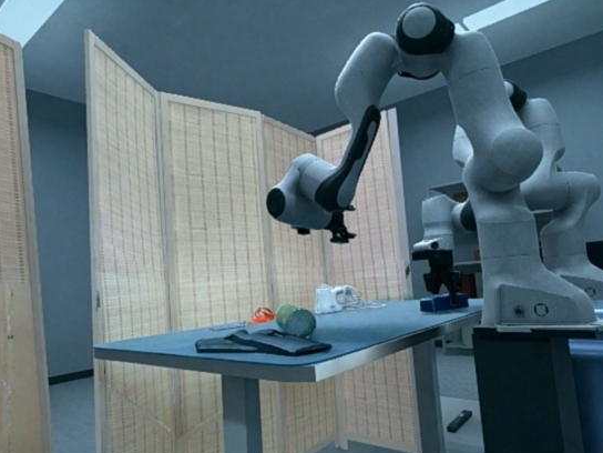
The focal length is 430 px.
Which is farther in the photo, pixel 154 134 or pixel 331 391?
pixel 331 391

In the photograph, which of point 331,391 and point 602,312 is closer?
point 602,312

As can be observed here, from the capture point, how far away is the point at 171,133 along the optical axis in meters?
1.804

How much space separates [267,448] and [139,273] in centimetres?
95.3

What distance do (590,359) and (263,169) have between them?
1.492 meters

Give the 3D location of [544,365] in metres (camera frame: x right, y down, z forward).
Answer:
(0.439, 0.251, 0.772)

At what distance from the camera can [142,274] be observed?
148.7cm

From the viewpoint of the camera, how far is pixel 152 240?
160.2cm

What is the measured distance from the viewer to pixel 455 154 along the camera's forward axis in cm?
140.9

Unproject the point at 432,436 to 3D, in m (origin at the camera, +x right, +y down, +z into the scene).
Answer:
(0.519, 0.831, 1.688)

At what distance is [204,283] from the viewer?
1.775m

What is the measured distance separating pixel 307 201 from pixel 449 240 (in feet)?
1.753

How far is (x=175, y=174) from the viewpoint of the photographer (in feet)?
5.856

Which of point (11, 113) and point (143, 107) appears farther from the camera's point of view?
point (143, 107)

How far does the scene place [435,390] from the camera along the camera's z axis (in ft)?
5.571

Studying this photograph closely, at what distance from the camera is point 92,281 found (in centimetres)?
121.6

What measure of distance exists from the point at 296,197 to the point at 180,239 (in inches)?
34.97

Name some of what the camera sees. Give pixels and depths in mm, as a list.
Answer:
- open box (438, 303): 1282 mm
- white garment steamer (325, 298): 1537 mm
- green can (289, 319): 925 mm
